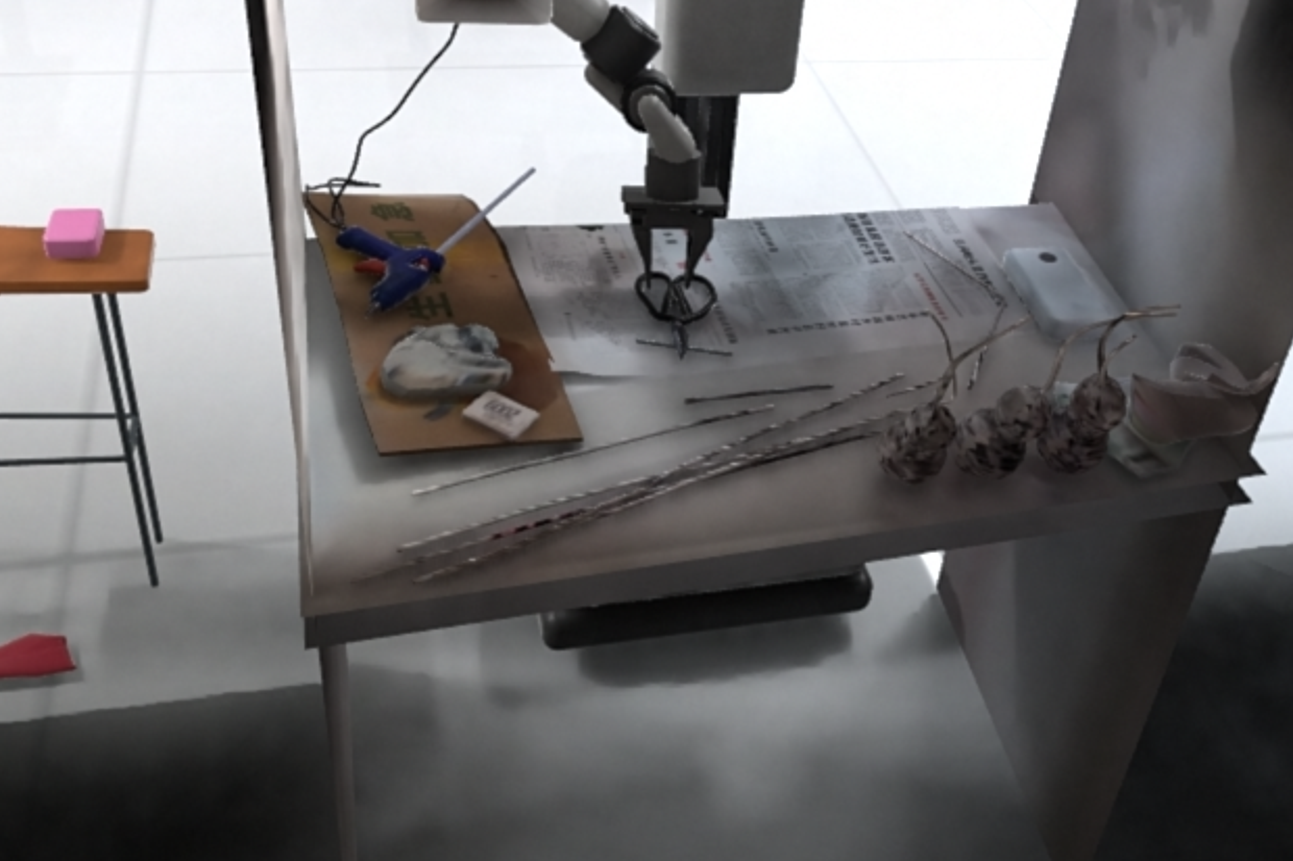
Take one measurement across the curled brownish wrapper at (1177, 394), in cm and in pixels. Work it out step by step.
Real size: about 11.8 cm
Opposite edges: (1130, 387), (1255, 406)
Size in the image = sqrt((1255 - 1130)^2 + (406 - 387)^2) = 126 px
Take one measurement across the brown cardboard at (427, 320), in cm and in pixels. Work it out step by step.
Real size: about 19.0 cm
Opposite edges: (348, 343), (523, 293)
Size in the image = sqrt((523 - 348)^2 + (343 - 293)^2) = 182 px
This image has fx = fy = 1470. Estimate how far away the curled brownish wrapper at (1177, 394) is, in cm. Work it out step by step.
Depth = focal length * real size / size in the image = 1470 * 11.8 / 126 = 137.7 cm
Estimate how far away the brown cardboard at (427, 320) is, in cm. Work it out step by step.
Depth = focal length * real size / size in the image = 1470 * 19.0 / 182 = 153.5 cm
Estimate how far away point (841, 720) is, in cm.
207.4
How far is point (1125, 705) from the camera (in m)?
1.700
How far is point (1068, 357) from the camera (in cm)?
155.7
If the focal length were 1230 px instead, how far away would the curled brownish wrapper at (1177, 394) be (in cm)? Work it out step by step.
Depth = focal length * real size / size in the image = 1230 * 11.8 / 126 = 115.2 cm
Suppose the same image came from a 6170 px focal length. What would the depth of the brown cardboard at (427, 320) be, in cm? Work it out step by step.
Depth = focal length * real size / size in the image = 6170 * 19.0 / 182 = 644.1 cm
